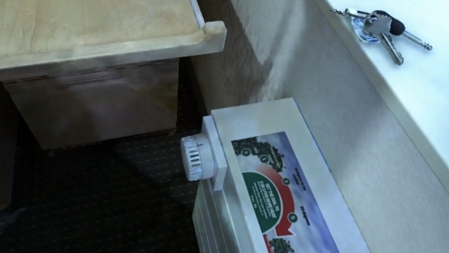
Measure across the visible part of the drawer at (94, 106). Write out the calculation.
Real size ~ 38.3 cm
Edges: (22, 116), (176, 96)
Size in the image = sqrt((176 - 22)**2 + (116 - 96)**2) = 155 px
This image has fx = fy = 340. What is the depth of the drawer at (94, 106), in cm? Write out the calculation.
Distance = focal length * real size / size in the image = 340 * 38.3 / 155 = 84.0 cm
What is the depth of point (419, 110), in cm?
27.8
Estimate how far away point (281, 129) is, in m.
0.46
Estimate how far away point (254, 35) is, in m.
0.60
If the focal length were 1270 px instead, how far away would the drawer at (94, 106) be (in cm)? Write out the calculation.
Distance = focal length * real size / size in the image = 1270 * 38.3 / 155 = 313.8 cm
